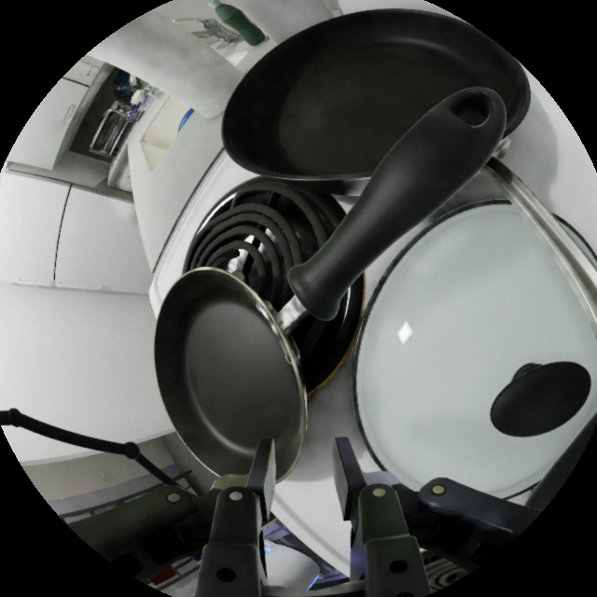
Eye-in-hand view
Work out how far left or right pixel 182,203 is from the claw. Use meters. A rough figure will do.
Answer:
Left: 0.18 meters.
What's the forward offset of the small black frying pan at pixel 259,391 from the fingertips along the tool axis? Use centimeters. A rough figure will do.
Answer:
9 centimeters.
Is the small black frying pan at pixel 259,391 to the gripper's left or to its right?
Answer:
Left.
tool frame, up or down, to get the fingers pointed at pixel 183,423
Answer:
Down.
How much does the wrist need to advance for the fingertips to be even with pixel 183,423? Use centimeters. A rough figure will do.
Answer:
12 centimeters.
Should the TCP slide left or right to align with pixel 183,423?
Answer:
Left.
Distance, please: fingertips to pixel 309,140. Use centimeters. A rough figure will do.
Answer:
23 centimeters.
